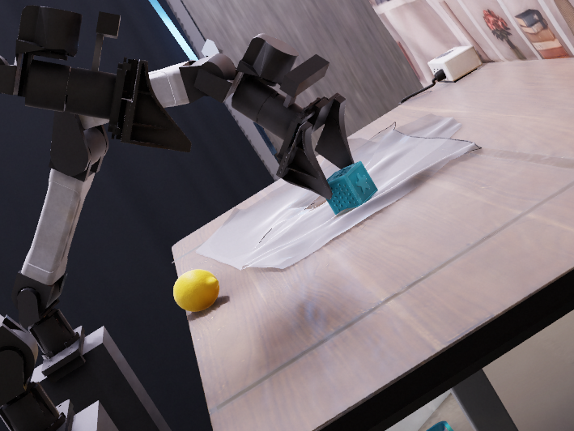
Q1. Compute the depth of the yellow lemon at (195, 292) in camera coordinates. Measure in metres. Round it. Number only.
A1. 1.7

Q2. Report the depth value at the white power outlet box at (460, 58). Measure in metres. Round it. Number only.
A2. 2.3

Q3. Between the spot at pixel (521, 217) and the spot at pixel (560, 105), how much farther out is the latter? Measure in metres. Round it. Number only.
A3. 0.4

